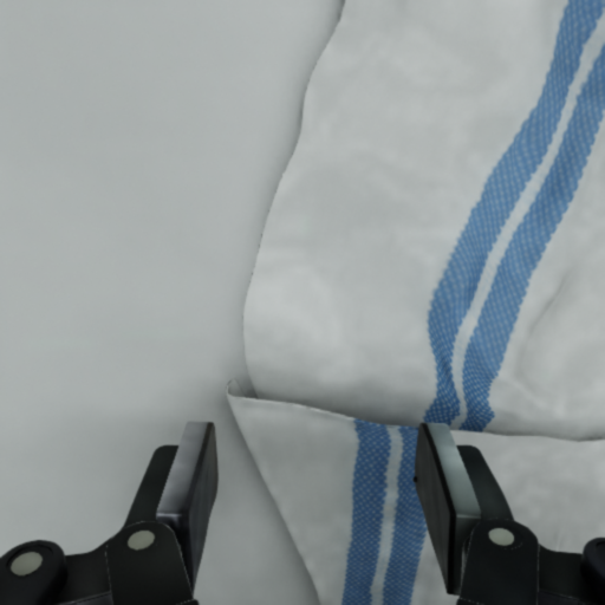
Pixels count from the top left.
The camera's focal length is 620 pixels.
Between the spot at pixel column 565, row 96 and the spot at pixel column 148, row 349, the one that comes first in depth is the spot at pixel column 565, row 96.
From where the picture was taken, the spot at pixel column 97, row 286 is about 19.7 centimetres away.
Relative to the camera, the spot at pixel column 43, row 247 sits at a depth of 19.2 centimetres.
